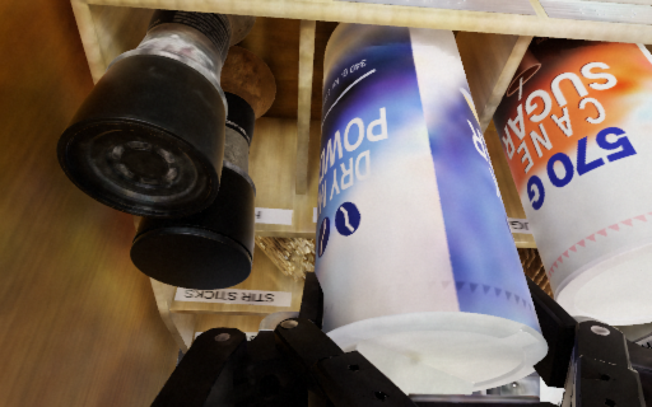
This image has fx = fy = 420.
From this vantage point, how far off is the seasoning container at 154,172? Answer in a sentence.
The camera is 17.0 centimeters from the seasoning container at 154,172.
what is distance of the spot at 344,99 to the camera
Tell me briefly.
Roughly 18.6 centimeters from the viewpoint.
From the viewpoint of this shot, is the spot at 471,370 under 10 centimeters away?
No.
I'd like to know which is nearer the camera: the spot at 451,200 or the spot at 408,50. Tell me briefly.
The spot at 451,200.
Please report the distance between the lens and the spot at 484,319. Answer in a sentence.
The depth is 11.2 centimeters.
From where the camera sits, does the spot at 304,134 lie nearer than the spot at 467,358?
No.
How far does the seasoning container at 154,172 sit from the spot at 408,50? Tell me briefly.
Best guess: 12.2 centimeters.
